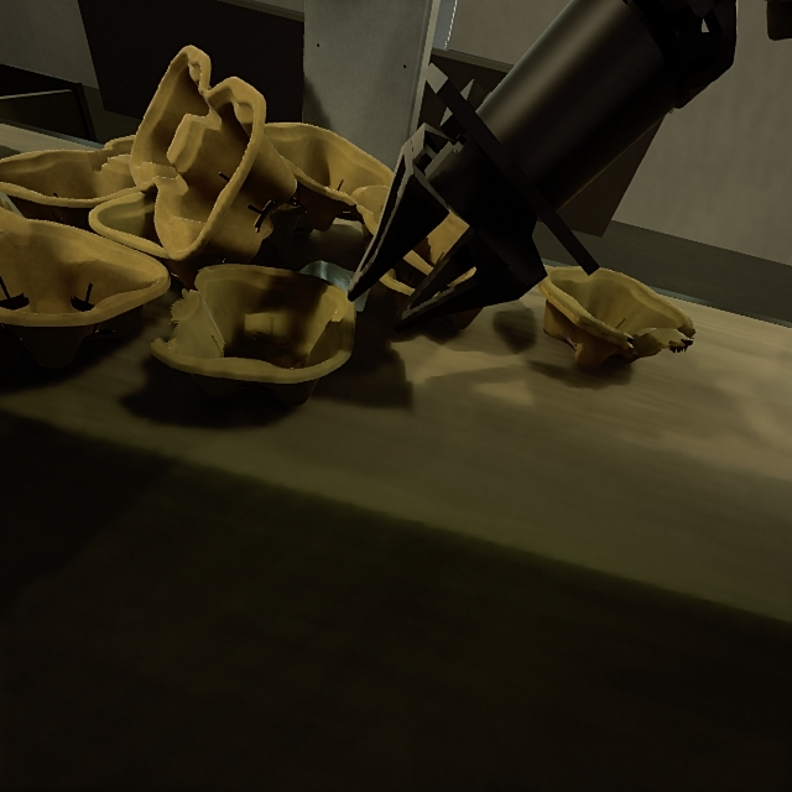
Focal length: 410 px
distance from camera to the tan cup carrier at [254, 178], in cm? Leave out the unit. Answer: 23.6
Say the depth of the tan single cup holder at [222, 311]. Use cm. Leave out the unit. Answer: 26.7
15 centimeters wide hole, the tan single cup holder at [222, 311] pass or not
Reply YES or NO. Answer: YES.
